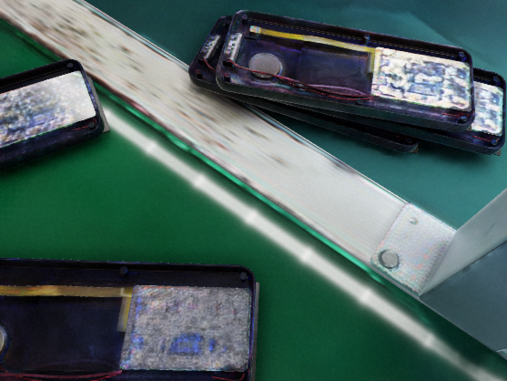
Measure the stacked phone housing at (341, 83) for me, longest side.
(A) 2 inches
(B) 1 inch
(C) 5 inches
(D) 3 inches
C

